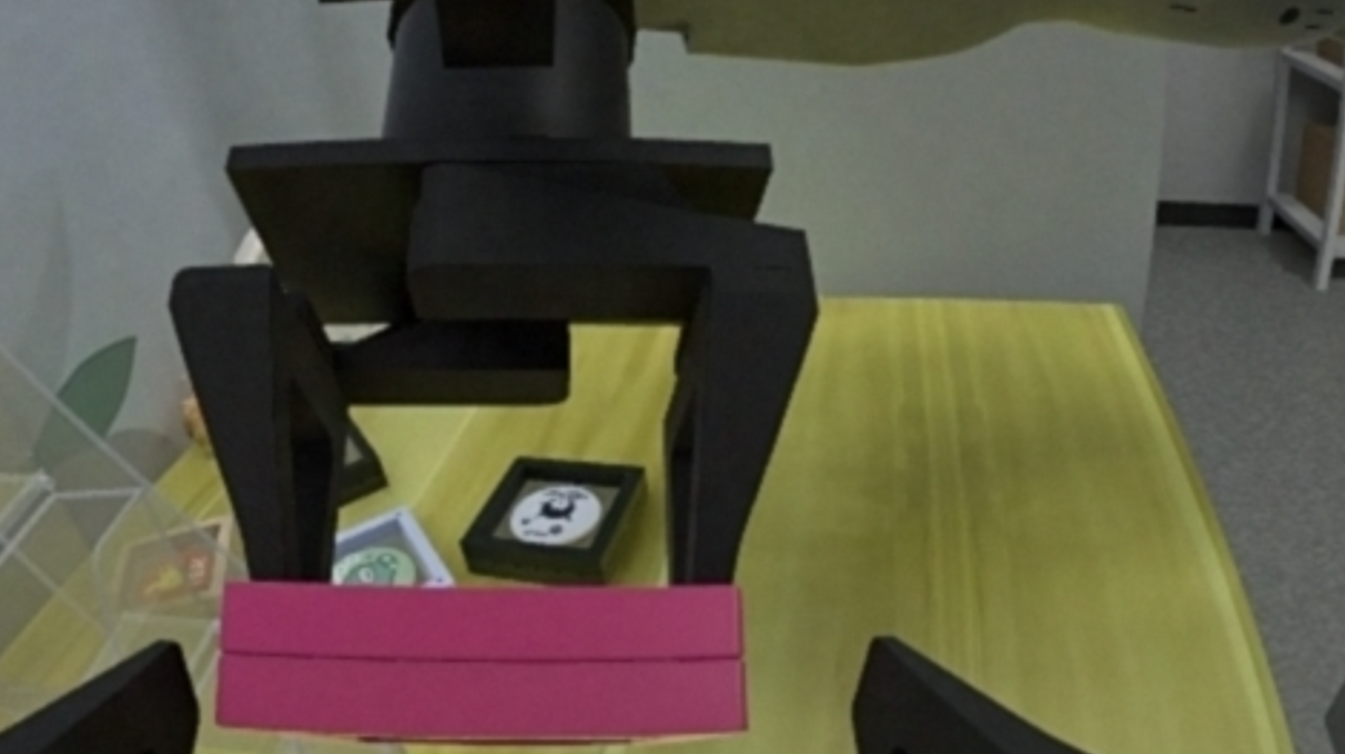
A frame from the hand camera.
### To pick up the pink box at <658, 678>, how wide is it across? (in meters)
0.020

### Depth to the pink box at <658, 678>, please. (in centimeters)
10.8

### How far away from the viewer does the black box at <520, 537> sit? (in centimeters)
40.6

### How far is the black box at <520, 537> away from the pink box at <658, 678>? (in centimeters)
30.0

